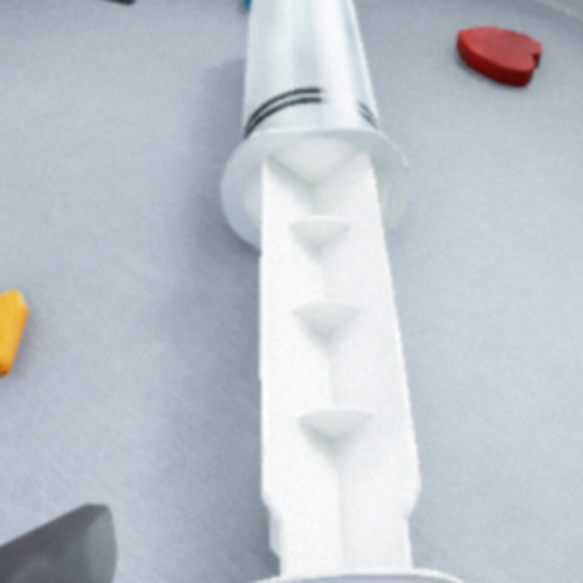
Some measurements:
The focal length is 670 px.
<question>How far do you reckon the syringe seen at (314,133) is from the orange block seen at (5,320)?</question>
<answer>About 6.3 inches</answer>
<question>Does the orange block seen at (5,320) appear closer to the camera than the red heart-shaped block seen at (517,61) in this picture? Answer yes or no.</question>
<answer>Yes</answer>
<question>How much more remote from the camera is the point at (42,79) than the point at (422,177)?</question>
<answer>About 3.3 inches</answer>
